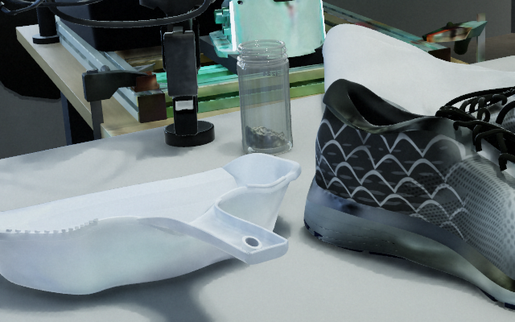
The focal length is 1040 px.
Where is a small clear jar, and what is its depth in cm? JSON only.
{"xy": [272, 113], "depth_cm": 94.9}
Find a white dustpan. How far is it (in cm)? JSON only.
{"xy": [178, 232], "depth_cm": 65.1}
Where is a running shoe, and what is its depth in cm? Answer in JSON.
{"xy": [365, 183], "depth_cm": 71.6}
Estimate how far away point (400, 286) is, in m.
0.68
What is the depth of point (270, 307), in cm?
66.4
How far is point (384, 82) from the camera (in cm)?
103.1
